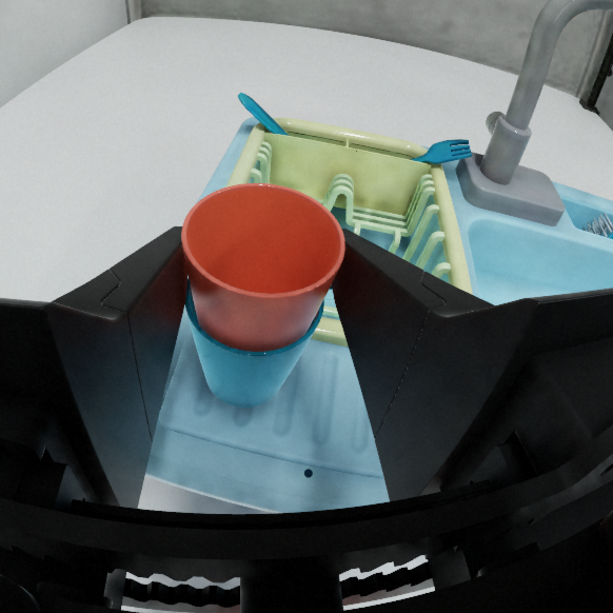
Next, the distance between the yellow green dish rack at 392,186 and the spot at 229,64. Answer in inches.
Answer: 18.7 inches
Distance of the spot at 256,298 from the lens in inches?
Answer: 3.3 inches
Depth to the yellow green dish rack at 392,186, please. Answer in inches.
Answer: 11.0 inches
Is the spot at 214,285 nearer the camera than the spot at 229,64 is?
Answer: yes
